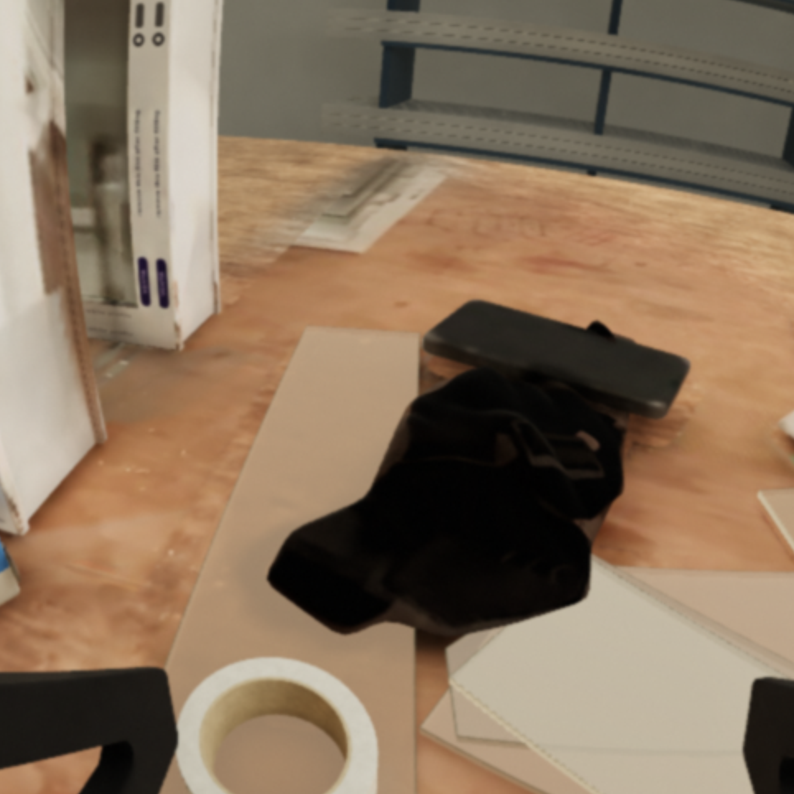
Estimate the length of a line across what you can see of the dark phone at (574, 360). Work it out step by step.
Real size ≈ 14.1 cm
Endpoints: (439, 322), (680, 391)
Size in the image = √((680 − 439)² + (391 − 322)²) = 251 px
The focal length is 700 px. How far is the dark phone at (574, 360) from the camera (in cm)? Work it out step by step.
Distance = focal length × real size ÷ size in the image = 700 × 14.1 ÷ 251 = 39.3 cm
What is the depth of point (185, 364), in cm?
38.9
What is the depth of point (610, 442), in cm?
32.2
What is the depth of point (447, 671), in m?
0.229
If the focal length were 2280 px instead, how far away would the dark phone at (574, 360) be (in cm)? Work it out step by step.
Distance = focal length × real size ÷ size in the image = 2280 × 14.1 ÷ 251 = 128.1 cm
